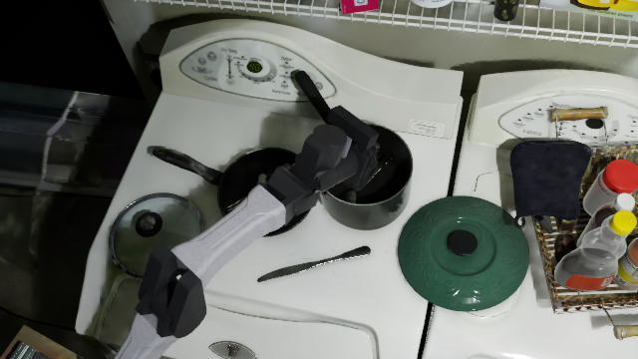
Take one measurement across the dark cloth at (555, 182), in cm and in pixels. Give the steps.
Physical size ~ 12.7 cm
Endpoints: (513, 185), (580, 181)
Size in pixels = sqrt((580 - 513)**2 + (185 - 181)**2) = 67 px
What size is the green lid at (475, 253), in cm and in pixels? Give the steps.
Physical size ~ 24.5 cm
Endpoints: (398, 253), (529, 253)
Size in pixels = 529 - 398 = 131 px
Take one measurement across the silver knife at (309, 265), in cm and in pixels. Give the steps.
Physical size ~ 22.8 cm
Endpoints: (257, 280), (370, 249)
Size in pixels = sqrt((370 - 257)**2 + (280 - 249)**2) = 117 px
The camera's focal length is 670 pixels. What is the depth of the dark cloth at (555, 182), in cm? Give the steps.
Depth = focal length * physical size / size in pixels = 670 * 12.7 / 67 = 127.0 cm
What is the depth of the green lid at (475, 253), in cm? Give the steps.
Depth = focal length * physical size / size in pixels = 670 * 24.5 / 131 = 125.3 cm
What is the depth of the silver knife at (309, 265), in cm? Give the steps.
Depth = focal length * physical size / size in pixels = 670 * 22.8 / 117 = 130.6 cm
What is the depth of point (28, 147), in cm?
247.1
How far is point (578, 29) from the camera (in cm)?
158.9
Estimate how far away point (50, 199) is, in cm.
251.0
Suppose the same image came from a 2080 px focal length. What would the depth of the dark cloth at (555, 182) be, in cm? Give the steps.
Depth = focal length * physical size / size in pixels = 2080 * 12.7 / 67 = 394.3 cm
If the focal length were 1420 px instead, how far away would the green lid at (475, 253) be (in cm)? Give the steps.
Depth = focal length * physical size / size in pixels = 1420 * 24.5 / 131 = 265.6 cm
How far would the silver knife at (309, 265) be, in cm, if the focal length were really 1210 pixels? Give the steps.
Depth = focal length * physical size / size in pixels = 1210 * 22.8 / 117 = 235.8 cm
